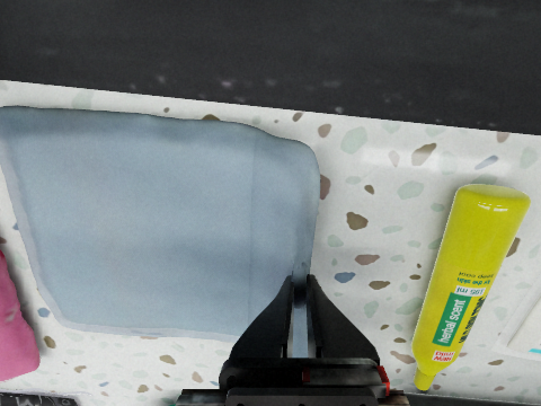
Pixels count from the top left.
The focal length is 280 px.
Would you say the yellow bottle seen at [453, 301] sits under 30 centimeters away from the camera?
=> yes
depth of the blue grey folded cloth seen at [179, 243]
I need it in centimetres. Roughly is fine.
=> 24 centimeters
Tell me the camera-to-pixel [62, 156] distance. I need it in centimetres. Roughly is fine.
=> 22 centimeters
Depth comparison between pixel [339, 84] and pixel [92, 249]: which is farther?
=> pixel [92, 249]
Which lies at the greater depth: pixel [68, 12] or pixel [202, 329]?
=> pixel [202, 329]
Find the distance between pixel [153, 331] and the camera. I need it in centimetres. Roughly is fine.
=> 29 centimeters
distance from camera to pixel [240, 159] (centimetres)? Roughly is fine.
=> 19 centimeters
